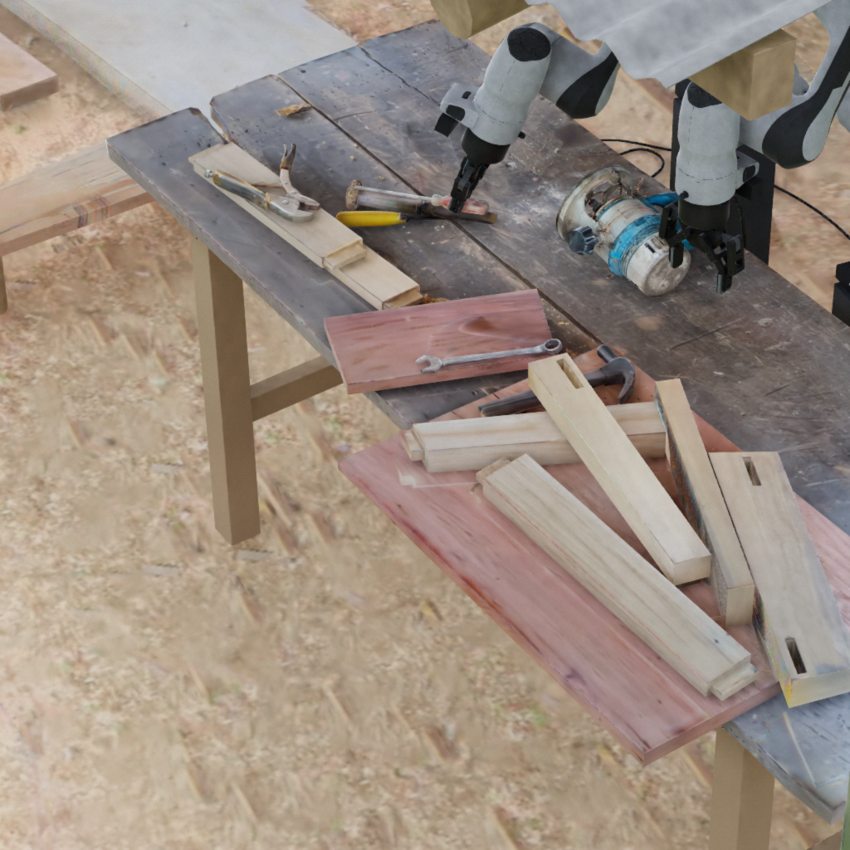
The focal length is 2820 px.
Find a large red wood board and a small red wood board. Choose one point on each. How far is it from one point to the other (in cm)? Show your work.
Large red wood board: pixel (631, 675), depth ≈ 389.8 cm
Small red wood board: pixel (463, 323), depth ≈ 451.6 cm
Offset in the image plane ≈ 55.5 cm
Depth offset = 451.6 - 389.8 = 61.8 cm
Distance = √(offset in the image plane² + depth offset²) = √(55.5² + 61.8²) = 83.1 cm
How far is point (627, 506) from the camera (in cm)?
409.0
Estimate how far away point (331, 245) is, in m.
4.666
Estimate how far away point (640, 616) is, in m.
3.947
